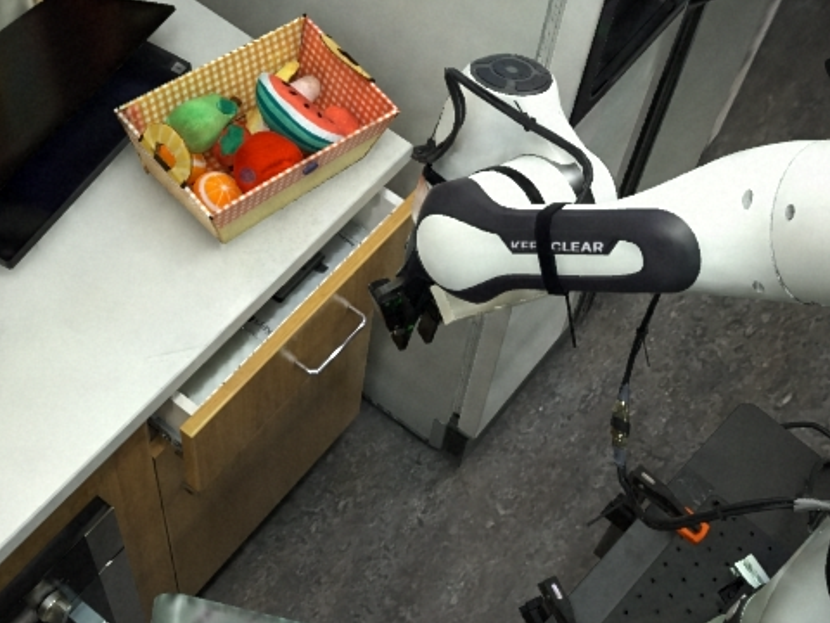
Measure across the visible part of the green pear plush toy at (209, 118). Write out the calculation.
Real span ≈ 5.0 cm
Opposite edges: (192, 98), (221, 131)
Span in the image = √((221 - 192)² + (131 - 98)²) = 44 px
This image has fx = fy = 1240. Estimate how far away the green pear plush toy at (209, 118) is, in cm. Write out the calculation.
Depth = focal length × real span / span in the image = 1240 × 5.0 / 44 = 140.9 cm
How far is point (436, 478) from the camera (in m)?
2.255
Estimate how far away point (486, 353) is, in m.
1.925
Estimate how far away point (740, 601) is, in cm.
122.3
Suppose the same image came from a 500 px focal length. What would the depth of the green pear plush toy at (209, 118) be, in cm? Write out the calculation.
Depth = focal length × real span / span in the image = 500 × 5.0 / 44 = 56.8 cm
